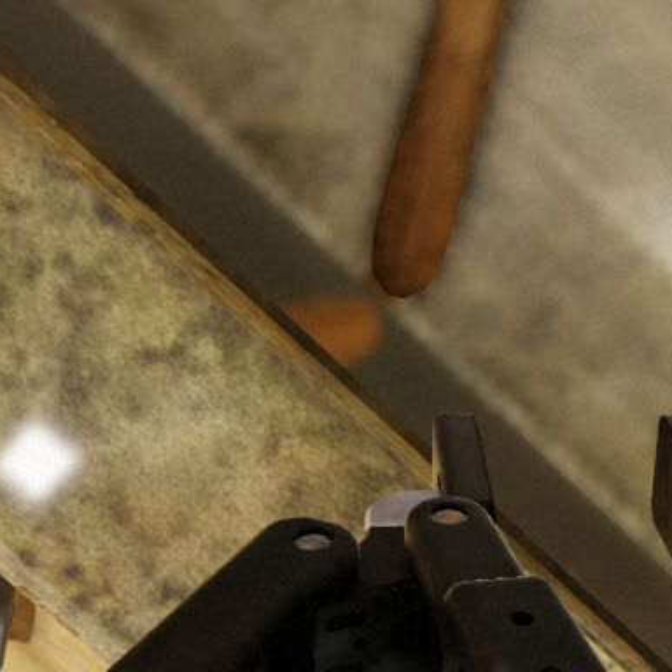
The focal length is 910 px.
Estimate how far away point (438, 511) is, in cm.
12.6
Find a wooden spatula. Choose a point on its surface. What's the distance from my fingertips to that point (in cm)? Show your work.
Where the fingertips would meet: pixel (560, 460), depth ≈ 17.2 cm
Wooden spatula: pixel (403, 252), depth ≈ 35.3 cm
Ahead = object depth - fingertip depth = 35.3 - 17.2 = 18.1 cm
Right of the fingertips ≈ -2.4 cm
Down from the fingertips ≈ -5.3 cm
Distance = √(ahead² + right² + down²) = √(18.1² + (-2.4)² + (-5.3)²) = 19.0 cm
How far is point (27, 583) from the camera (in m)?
0.22
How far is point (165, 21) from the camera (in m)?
0.35
